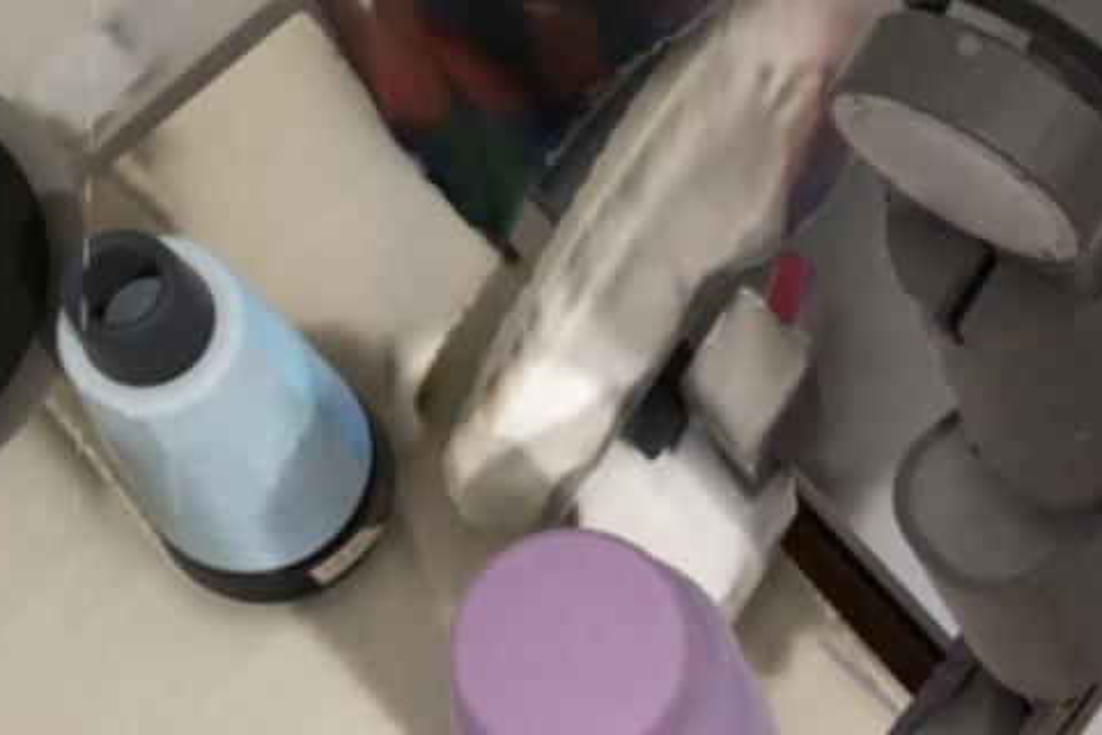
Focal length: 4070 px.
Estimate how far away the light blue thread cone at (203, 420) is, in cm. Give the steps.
True size ≈ 6.4 cm
Edge pixels: (133, 492), (294, 330)
Size in pixels = sqrt((294 - 133)^2 + (492 - 330)^2) = 228 px
Depth = focal length * true size / size in pixels = 4070 * 6.4 / 228 = 114.2 cm
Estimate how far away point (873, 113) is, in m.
0.73
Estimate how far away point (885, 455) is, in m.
1.18
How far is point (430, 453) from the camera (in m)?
1.18
